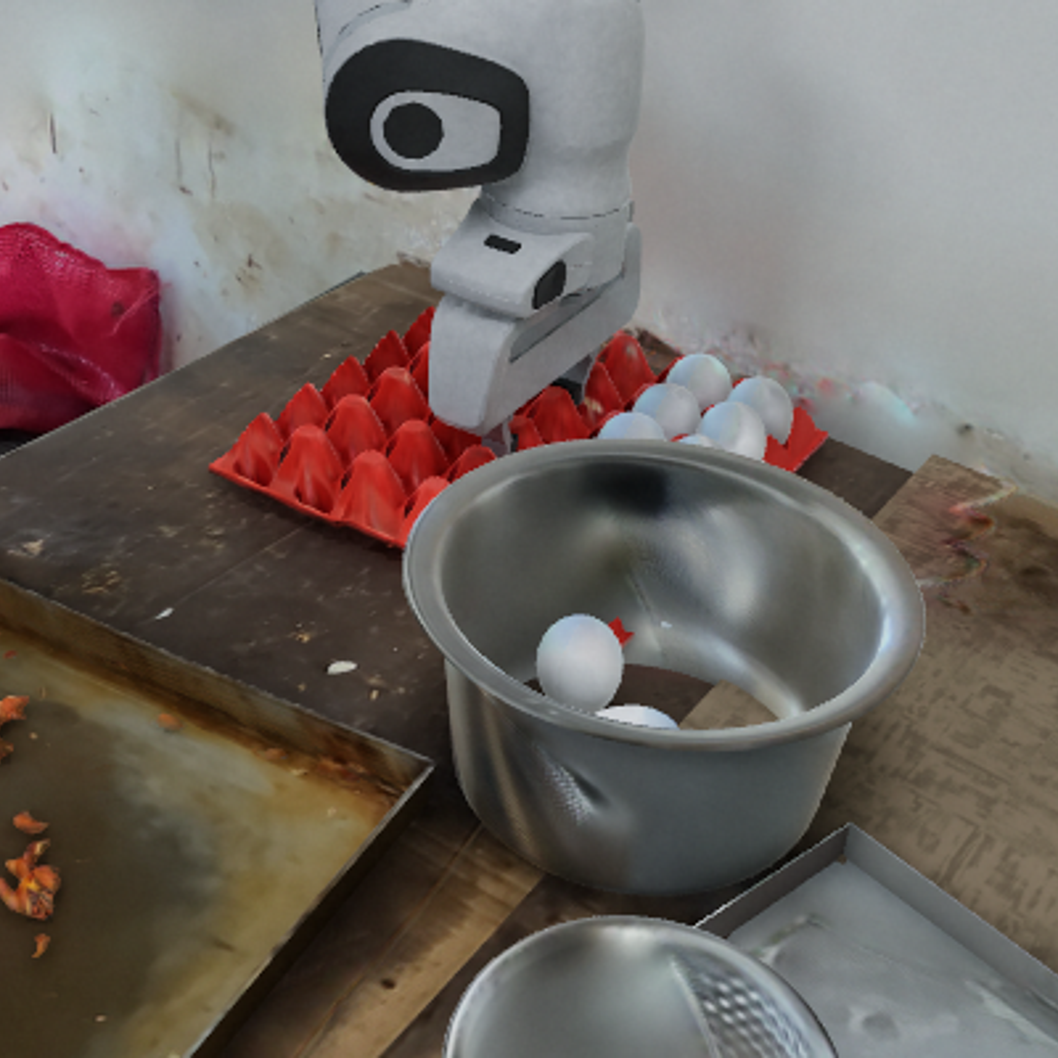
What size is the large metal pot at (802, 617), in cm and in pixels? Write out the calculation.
Physical size: about 23.4 cm
Edge pixels: (424, 507), (830, 776)
Size in the image = sqrt((830 - 424)^2 + (776 - 507)^2) = 487 px
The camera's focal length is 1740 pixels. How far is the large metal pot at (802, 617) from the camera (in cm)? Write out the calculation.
Distance from the camera = focal length * physical size / size in the image = 1740 * 23.4 / 487 = 83.6 cm
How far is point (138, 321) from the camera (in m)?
1.551
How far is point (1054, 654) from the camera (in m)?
1.013
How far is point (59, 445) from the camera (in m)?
1.109
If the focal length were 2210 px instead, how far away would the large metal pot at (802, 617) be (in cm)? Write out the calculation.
Distance from the camera = focal length * physical size / size in the image = 2210 * 23.4 / 487 = 106.2 cm
